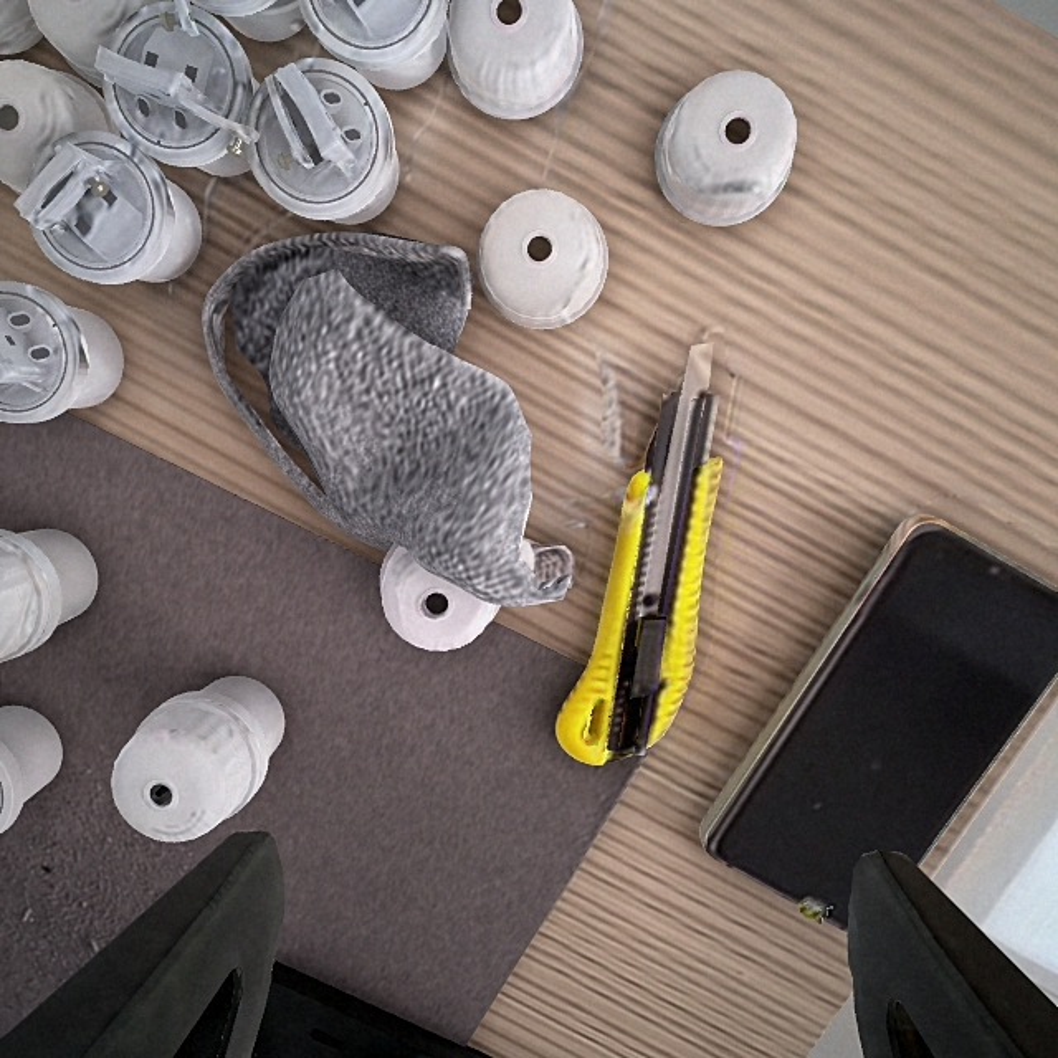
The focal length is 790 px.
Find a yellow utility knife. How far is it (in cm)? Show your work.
Pixel: (627, 723)
Edge pixels: (603, 765), (716, 395)
Size in the image = √((716 - 603)² + (765 - 395)²) = 387 px
Actual size ≈ 15.1 cm
Depth = focal length · actual size / size in the image = 790 · 15.1 / 387 = 30.8 cm
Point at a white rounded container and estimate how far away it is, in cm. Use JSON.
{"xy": [258, 721], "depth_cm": 31.2}
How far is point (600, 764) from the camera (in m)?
0.318
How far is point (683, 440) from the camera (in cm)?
30.0
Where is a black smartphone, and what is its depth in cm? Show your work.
Pixel: (838, 784)
Edge pixels: (780, 897), (1008, 557)
Size in the image = √((1008 - 780)² + (897 - 557)²) = 409 px
Actual size ≈ 16.2 cm
Depth = focal length · actual size / size in the image = 790 · 16.2 / 409 = 31.3 cm
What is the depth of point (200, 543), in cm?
32.7
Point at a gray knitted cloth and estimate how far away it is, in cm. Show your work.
Pixel: (409, 480)
Edge pixels: (311, 234), (434, 574)
Size in the image = √((434 - 311)² + (574 - 234)²) = 362 px
Actual size ≈ 13.2 cm
Depth = focal length · actual size / size in the image = 790 · 13.2 / 362 = 28.8 cm
